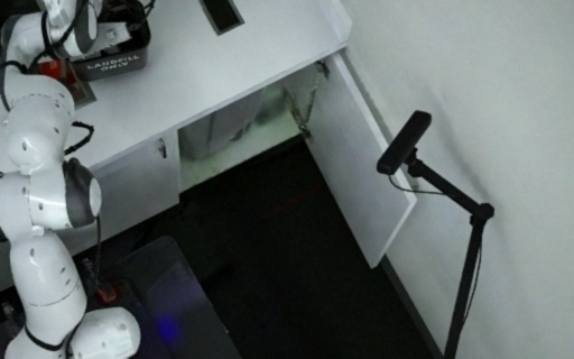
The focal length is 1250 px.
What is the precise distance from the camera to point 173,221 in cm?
358.6

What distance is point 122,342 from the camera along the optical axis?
91.55 inches

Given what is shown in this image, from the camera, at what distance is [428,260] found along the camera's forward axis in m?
3.105

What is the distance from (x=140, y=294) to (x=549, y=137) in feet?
3.621

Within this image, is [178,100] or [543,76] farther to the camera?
[178,100]

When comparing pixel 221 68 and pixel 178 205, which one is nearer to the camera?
pixel 221 68

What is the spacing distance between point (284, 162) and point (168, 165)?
0.601 meters

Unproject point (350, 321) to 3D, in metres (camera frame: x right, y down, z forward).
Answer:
(0.179, 0.401, 3.537)

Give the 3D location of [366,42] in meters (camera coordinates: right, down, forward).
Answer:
(0.173, -0.300, 2.738)

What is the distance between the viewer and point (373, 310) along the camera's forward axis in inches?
139.77

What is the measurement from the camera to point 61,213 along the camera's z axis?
2.144 m

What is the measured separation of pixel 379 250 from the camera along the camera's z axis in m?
3.302

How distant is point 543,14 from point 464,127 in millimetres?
569

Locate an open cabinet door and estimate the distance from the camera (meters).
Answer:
[342, 153], 3.216 meters

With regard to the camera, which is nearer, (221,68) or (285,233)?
(221,68)

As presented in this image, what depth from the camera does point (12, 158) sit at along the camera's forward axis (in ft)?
7.083

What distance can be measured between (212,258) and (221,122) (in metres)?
0.504

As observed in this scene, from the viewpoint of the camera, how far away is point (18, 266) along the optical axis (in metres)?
2.138
